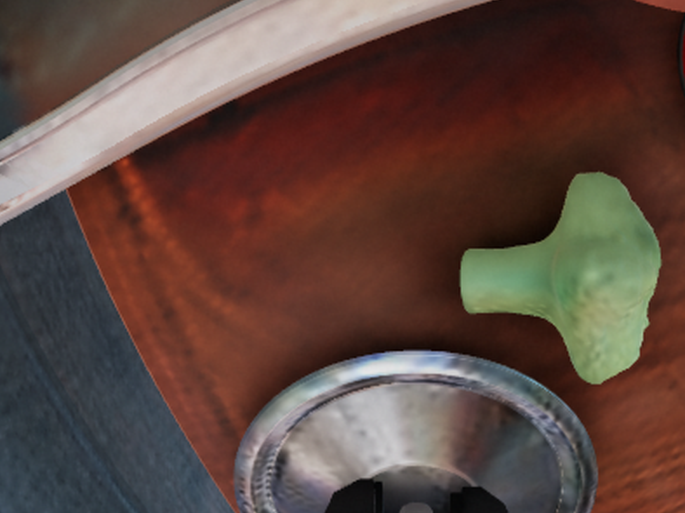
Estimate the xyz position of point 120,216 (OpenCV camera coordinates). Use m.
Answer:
(-0.054, -0.010, 0.117)

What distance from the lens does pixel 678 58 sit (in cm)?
8.8

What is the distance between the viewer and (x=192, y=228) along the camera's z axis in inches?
4.56

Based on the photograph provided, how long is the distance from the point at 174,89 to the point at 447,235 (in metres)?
0.063

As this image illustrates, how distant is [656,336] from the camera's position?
0.362ft

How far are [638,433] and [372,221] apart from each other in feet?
0.311

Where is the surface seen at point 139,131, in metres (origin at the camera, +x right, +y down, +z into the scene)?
(-0.036, -0.022, 0.086)

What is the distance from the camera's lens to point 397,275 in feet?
0.373

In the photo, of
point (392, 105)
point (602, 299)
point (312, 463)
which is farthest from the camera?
point (312, 463)

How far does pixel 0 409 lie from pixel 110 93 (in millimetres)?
139

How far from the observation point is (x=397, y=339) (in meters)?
0.119

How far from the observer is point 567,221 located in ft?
0.285

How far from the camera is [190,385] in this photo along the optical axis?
0.426 ft

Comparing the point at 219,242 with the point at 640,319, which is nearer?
the point at 640,319

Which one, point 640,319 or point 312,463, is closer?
point 640,319

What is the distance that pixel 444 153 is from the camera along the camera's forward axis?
4.09 inches

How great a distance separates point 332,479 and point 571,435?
0.061 meters
